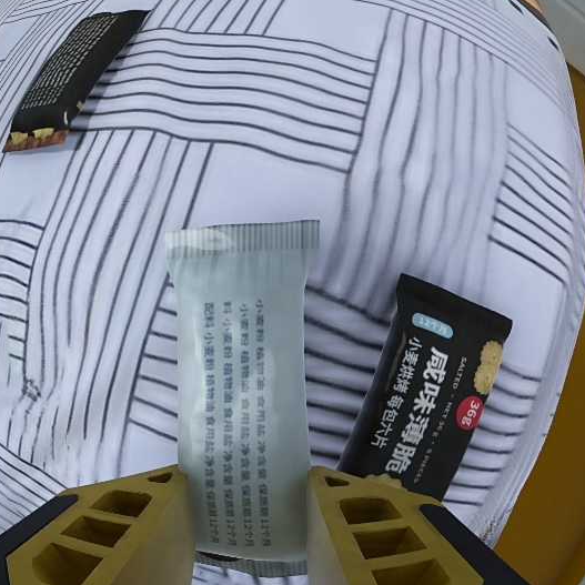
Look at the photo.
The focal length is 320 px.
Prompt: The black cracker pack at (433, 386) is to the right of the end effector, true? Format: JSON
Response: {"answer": true}

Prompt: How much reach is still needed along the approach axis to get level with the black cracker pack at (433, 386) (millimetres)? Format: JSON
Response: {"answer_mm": 32}

